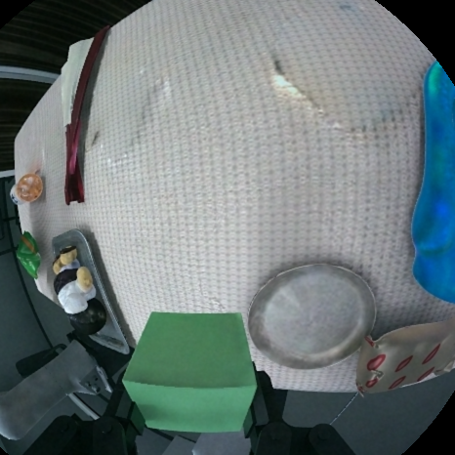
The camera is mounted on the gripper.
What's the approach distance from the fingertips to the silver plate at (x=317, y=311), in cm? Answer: ~8.4 centimetres
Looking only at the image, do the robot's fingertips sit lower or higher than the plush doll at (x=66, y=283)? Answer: lower
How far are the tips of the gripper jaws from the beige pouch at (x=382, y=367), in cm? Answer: ~18.1 centimetres
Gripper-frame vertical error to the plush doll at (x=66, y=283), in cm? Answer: 6.3 centimetres down
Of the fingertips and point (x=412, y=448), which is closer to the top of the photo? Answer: the fingertips
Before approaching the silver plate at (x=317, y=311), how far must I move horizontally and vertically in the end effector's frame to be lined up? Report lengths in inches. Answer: 4.8 inches to the right, then 1.0 inches down
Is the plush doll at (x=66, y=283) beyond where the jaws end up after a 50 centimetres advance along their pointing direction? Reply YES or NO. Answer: NO
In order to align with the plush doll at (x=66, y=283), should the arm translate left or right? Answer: left
